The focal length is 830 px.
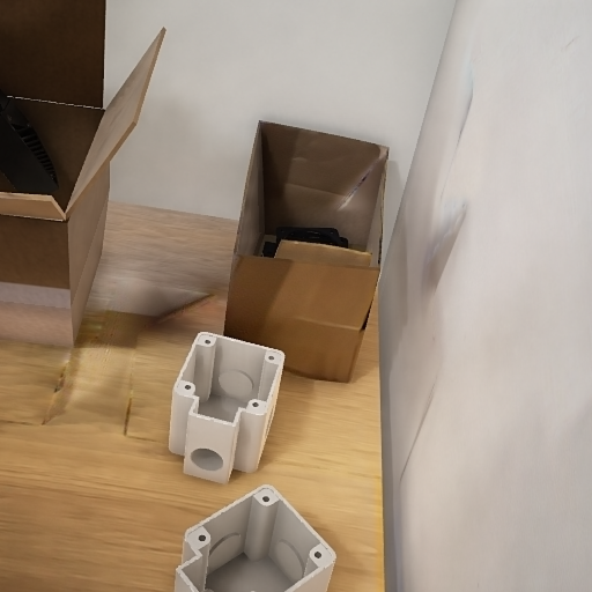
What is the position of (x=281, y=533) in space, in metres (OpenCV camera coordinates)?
(-0.008, 0.126, 0.441)

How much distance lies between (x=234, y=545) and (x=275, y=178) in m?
0.314

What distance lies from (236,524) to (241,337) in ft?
0.474

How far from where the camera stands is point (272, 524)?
44.1cm

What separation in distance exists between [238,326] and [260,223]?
14.9 centimetres

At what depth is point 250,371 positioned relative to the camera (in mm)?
527

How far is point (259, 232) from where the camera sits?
2.165 feet

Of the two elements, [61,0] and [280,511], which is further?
[61,0]

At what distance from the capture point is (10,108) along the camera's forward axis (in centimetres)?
55.1

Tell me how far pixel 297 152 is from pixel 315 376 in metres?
0.185

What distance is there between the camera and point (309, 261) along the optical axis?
508 millimetres

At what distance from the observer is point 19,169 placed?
56.1 cm

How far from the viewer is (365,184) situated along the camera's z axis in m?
0.662

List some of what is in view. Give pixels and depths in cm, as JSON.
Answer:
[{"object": "white junction box", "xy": [213, 411], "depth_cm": 53.6}, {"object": "cardboard box", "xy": [288, 162], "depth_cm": 65.4}]

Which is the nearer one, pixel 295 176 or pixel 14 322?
pixel 14 322

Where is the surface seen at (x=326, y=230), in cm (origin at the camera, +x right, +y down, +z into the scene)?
(2.5, -5.3, 67.4)

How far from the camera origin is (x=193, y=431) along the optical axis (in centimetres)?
47.1

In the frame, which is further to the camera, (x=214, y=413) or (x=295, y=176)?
(x=295, y=176)
